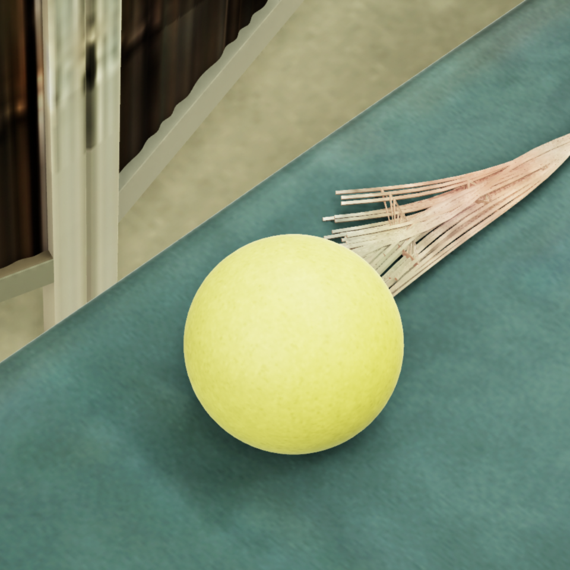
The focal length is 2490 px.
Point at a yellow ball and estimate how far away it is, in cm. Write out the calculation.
Pixel: (320, 335)
Edges: (293, 233), (293, 454)
Span in the image = 454 - 233 = 221 px
Physical span: about 5.2 cm
Depth = focal length * physical span / span in the image = 2490 * 5.2 / 221 = 58.6 cm
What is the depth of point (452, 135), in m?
0.68
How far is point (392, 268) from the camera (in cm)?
64.6
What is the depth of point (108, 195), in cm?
144.0
